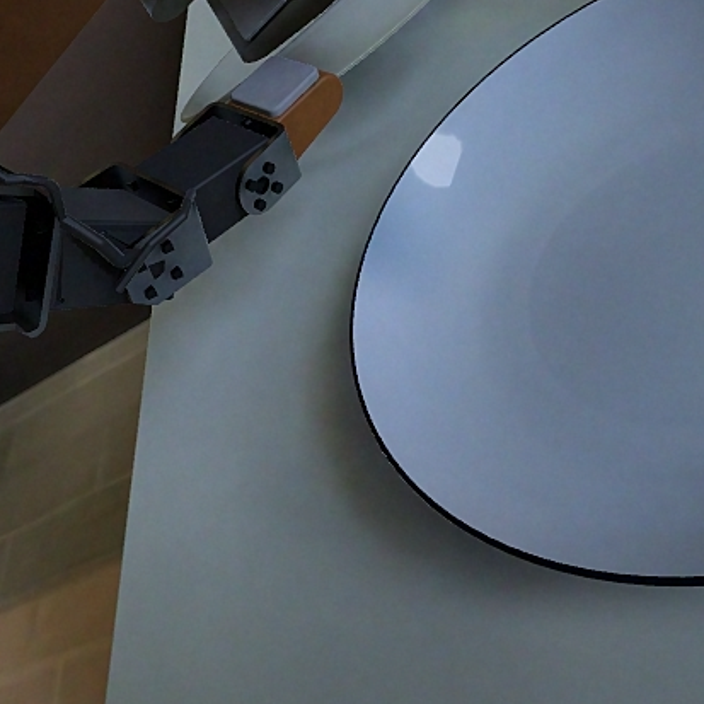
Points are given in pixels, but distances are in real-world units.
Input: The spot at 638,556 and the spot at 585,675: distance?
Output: roughly 39 mm
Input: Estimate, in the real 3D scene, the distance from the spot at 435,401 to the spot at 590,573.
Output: roughly 74 mm
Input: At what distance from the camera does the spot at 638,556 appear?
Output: roughly 160 mm
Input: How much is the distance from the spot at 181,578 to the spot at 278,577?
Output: roughly 44 mm
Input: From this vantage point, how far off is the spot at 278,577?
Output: roughly 246 mm
